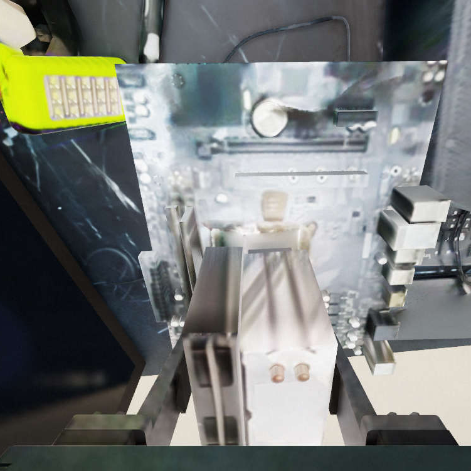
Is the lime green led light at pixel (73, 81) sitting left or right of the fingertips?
Left
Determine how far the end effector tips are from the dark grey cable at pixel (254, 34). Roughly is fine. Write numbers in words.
Thirty-two centimetres
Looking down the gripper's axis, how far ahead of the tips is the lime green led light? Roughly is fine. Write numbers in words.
Eighteen centimetres
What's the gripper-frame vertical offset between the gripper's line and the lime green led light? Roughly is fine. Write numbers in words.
Up: seventeen centimetres
